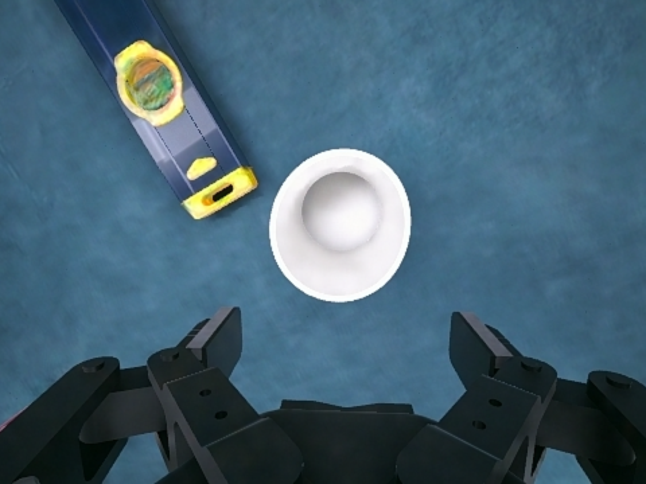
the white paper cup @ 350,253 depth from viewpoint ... 23.9 centimetres
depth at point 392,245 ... 18.8 centimetres
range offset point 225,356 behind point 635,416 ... 5.0 centimetres
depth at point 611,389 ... 8.6 centimetres
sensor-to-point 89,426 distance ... 9.3 centimetres
